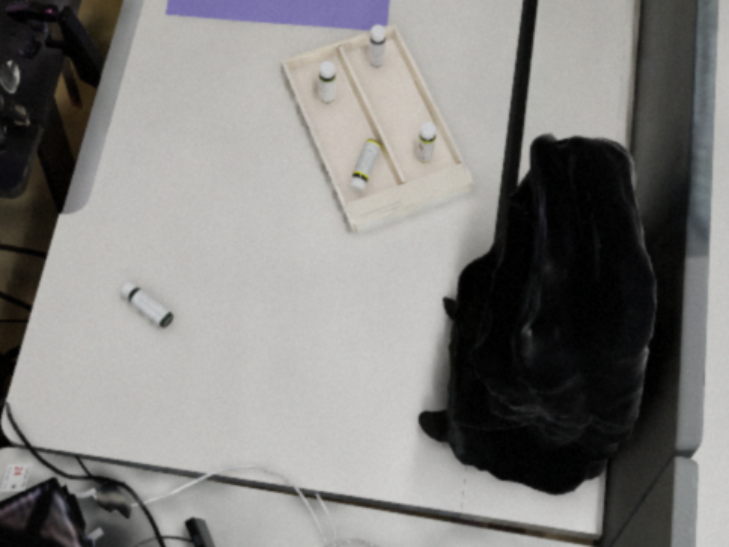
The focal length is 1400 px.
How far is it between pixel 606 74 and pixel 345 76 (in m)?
0.382

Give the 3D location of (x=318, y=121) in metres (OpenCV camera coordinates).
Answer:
(-0.066, -0.218, 1.988)

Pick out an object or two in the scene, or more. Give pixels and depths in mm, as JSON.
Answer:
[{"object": "black bag", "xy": [524, 386], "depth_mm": 1465}, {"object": "black box", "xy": [26, 523], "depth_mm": 1694}, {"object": "small hub", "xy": [198, 529], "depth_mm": 1689}]

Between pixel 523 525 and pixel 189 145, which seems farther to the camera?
pixel 189 145

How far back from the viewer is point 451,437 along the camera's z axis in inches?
69.43

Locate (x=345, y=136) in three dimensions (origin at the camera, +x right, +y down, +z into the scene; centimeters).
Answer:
(-2.7, -19.5, 197.9)

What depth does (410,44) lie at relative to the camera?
2.051 metres

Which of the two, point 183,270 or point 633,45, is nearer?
point 183,270

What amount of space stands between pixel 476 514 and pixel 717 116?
693 mm

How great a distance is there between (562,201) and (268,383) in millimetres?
538

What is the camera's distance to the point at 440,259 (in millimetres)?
1902

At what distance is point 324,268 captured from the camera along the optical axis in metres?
1.891

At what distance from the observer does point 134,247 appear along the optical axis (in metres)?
1.897

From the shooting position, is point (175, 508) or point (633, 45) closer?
point (175, 508)

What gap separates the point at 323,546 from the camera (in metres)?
1.731

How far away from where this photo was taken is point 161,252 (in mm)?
1895

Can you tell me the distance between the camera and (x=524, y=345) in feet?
4.646

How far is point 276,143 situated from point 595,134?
1.499 feet
